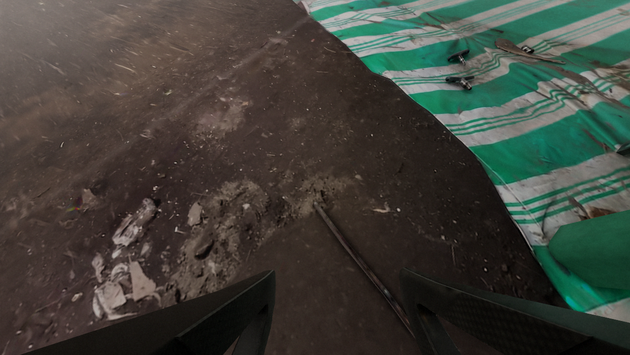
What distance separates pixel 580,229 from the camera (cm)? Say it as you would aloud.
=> Twenty-four centimetres
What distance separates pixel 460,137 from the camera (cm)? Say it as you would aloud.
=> Thirty-five centimetres
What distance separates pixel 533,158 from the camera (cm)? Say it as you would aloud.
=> Thirty-three centimetres
